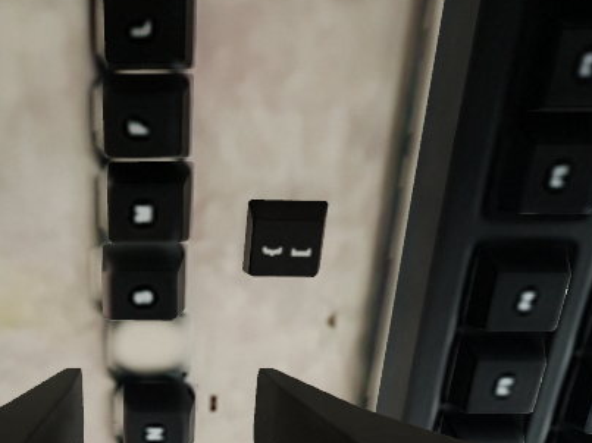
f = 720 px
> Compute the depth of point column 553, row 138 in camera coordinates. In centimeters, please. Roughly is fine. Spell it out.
fourteen centimetres
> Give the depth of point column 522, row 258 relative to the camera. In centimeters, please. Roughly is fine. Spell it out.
fifteen centimetres
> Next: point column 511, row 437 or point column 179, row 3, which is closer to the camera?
point column 179, row 3
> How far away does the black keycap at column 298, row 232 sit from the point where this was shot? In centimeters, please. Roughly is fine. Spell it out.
fifteen centimetres
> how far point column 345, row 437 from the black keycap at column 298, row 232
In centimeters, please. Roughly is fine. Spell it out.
eight centimetres
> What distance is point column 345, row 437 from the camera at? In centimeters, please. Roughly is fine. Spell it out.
eight centimetres
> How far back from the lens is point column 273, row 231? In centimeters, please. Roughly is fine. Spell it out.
fifteen centimetres
